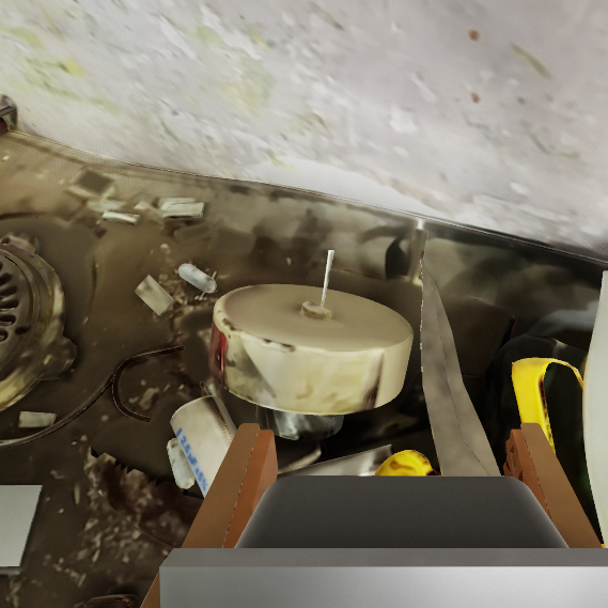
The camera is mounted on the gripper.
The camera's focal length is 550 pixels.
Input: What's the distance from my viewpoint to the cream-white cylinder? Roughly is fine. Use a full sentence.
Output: In camera coordinates, the cream-white cylinder has a depth of 0.23 meters.
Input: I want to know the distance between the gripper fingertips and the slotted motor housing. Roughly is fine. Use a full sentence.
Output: The slotted motor housing is located 0.30 meters from the end effector's fingertips.
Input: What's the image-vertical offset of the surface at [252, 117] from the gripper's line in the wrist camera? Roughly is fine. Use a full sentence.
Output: For the arm to point straight at the surface at [252, 117], its up/down shift in the gripper's own frame is 0.04 meters up.
